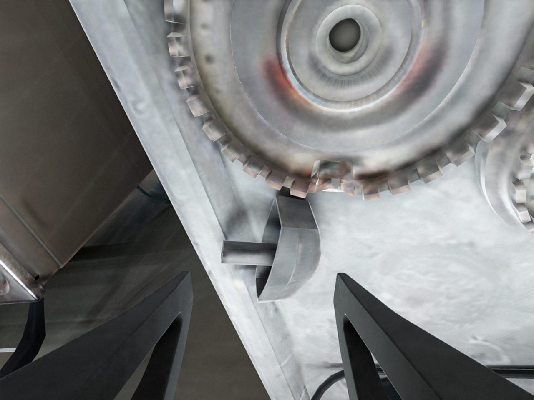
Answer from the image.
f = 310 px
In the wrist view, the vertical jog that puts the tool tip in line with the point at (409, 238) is 0.3 inches up.
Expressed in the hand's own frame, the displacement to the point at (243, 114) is 0.2 inches left, 2.4 inches up and 0.3 inches forward.
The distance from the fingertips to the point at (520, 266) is 4.2 inches.
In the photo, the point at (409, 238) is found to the right of the gripper.
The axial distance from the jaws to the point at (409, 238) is 0.7 inches.
